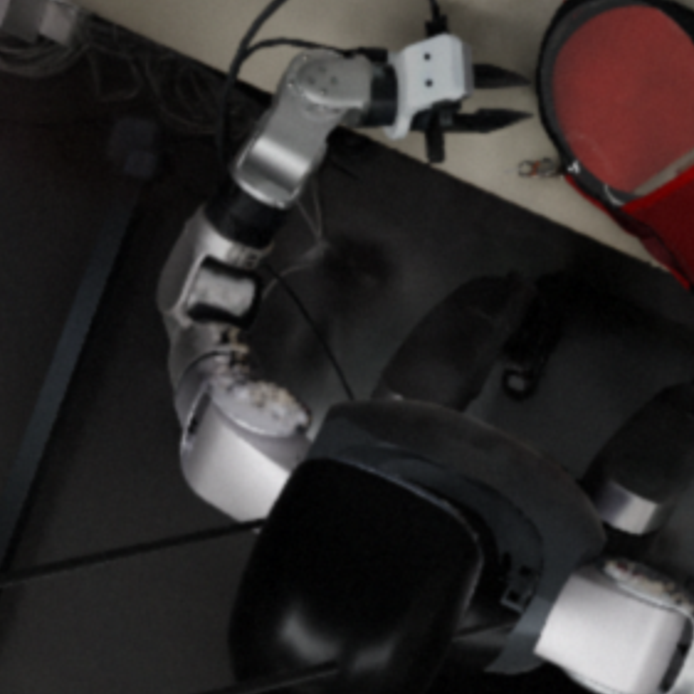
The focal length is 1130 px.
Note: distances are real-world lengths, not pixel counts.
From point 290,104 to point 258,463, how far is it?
28.2 centimetres

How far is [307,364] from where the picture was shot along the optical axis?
1.873 meters

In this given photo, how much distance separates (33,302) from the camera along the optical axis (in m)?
1.994

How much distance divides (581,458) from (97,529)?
82.3 centimetres

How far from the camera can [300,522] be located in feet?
1.795

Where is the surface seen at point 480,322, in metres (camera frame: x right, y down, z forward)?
(0.145, -0.027, 1.213)

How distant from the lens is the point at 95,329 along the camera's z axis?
184.9 centimetres

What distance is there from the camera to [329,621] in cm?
52.7

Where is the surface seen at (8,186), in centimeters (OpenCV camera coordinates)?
(-57.1, -27.5, 200.5)

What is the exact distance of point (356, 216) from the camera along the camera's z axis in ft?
6.070

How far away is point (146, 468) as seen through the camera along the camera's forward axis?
6.377 ft

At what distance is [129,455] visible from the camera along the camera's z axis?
1951 mm

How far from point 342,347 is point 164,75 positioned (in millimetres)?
548

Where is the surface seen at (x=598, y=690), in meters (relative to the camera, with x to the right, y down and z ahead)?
(0.157, 0.214, 0.695)

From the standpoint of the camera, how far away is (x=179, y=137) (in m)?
1.914
